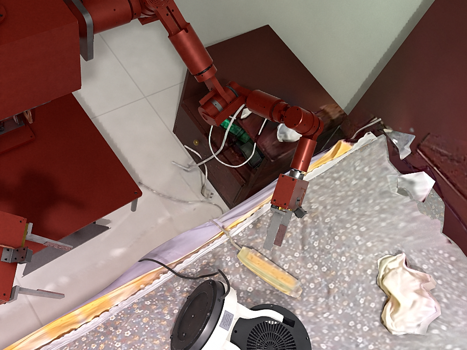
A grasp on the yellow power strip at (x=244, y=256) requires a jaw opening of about 0.05 metres.
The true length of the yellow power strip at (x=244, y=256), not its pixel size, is 0.20 metres.
